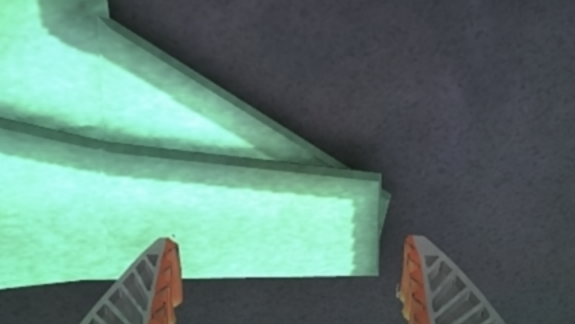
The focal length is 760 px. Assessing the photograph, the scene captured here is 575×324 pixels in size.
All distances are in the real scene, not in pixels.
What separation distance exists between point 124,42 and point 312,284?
0.098 metres

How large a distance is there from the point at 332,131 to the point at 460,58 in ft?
0.122

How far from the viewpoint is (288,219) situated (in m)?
0.197

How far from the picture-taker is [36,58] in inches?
6.44

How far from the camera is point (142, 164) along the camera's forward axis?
0.179 metres

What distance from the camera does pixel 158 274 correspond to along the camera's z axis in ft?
0.458

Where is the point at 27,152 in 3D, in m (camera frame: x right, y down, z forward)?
(-0.059, -0.002, 0.173)

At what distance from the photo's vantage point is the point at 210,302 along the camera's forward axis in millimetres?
224

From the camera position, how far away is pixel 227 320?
9.06 inches

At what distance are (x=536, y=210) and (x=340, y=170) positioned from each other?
0.226 feet

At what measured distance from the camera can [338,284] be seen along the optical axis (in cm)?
22.9

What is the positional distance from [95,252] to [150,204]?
0.067ft

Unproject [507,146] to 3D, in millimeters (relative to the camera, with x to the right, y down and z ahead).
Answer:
(60, -4, 206)

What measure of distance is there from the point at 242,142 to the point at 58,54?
4.8cm

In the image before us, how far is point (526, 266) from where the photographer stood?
0.778 ft

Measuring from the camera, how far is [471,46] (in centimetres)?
18.5

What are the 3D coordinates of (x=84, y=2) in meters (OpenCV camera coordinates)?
(-0.042, -0.034, 0.158)
